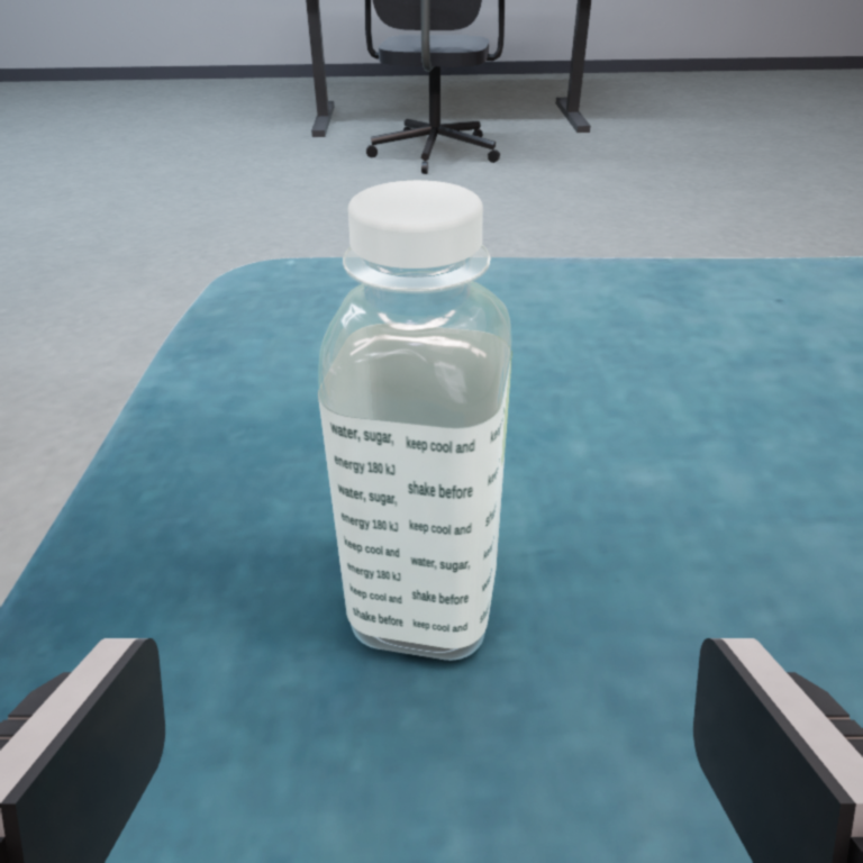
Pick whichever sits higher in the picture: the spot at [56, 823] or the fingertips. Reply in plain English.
In the picture, the fingertips appear higher than the spot at [56, 823].
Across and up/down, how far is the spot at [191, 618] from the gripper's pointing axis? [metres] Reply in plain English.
The sideways and vertical offset from the gripper's axis to the spot at [191, 618] is 0.106m to the left and 0.083m down.
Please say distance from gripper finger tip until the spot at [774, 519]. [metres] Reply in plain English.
The spot at [774, 519] is located 0.293m from the end effector's fingertips.
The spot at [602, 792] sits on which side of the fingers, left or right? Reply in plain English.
Compared with the jaws, the spot at [602, 792] is off to the right.
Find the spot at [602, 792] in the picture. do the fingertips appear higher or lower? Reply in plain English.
The fingertips are higher in the picture.
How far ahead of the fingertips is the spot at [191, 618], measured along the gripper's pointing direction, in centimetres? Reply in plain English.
The approach depth from the fingertips to the spot at [191, 618] is about 17.6cm.
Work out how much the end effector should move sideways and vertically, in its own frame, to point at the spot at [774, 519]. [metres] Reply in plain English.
In the gripper frame, pointing the fingers straight at the spot at [774, 519] calls for a shift of 0.175m to the right and 0.055m down.
